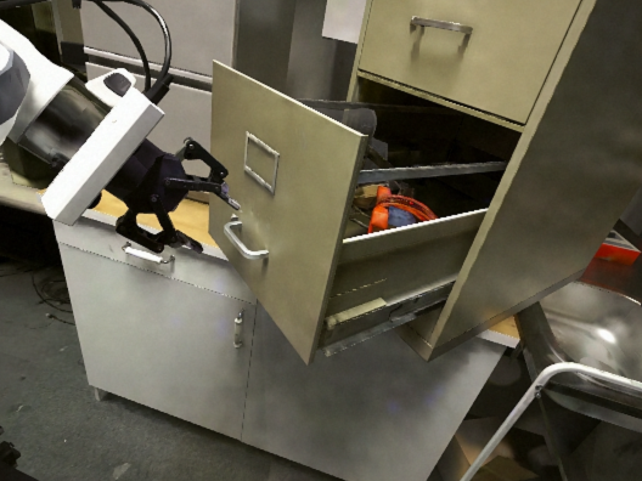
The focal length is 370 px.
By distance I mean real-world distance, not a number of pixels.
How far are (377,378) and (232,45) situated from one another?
0.89 metres

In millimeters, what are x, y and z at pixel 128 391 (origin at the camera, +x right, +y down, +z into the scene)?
(-684, 538, 1328)

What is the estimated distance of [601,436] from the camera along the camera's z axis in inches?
53.23

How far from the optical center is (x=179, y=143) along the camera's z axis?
0.97 metres

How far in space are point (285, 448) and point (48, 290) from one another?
1.47 m

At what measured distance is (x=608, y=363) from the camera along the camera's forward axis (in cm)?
101.9

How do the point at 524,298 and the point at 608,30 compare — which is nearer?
the point at 608,30

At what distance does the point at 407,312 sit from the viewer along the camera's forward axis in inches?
23.19

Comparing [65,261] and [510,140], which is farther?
[510,140]

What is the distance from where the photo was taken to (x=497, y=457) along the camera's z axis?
1.30 meters

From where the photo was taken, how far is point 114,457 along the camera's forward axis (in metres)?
1.28

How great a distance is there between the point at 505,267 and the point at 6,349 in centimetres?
191.1

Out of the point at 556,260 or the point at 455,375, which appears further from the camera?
the point at 455,375

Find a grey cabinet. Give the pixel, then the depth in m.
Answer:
(175, 332), 1.111 m

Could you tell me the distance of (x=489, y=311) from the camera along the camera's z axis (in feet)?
2.47

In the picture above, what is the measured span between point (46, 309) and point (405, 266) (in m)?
1.92

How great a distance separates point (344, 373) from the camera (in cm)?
101.2

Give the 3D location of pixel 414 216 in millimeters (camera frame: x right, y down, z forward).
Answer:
(163, -41, 647)
